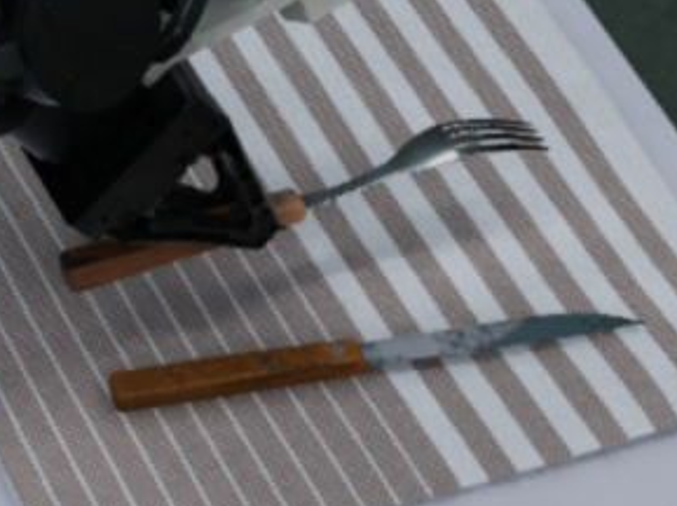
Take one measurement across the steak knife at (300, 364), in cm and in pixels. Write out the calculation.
True size ≈ 20.0 cm
Edges: (110, 393), (619, 316)
Apparent size = √((619 - 110)² + (393 - 316)²) = 515 px
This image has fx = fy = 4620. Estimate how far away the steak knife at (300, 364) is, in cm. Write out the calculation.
Distance from the camera = focal length · true size / apparent size = 4620 · 20.0 / 515 = 179.4 cm
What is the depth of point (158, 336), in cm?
176.7
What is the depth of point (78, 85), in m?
1.57
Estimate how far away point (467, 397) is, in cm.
174.0
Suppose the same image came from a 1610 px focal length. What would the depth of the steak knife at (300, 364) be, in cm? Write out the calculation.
Distance from the camera = focal length · true size / apparent size = 1610 · 20.0 / 515 = 62.5 cm
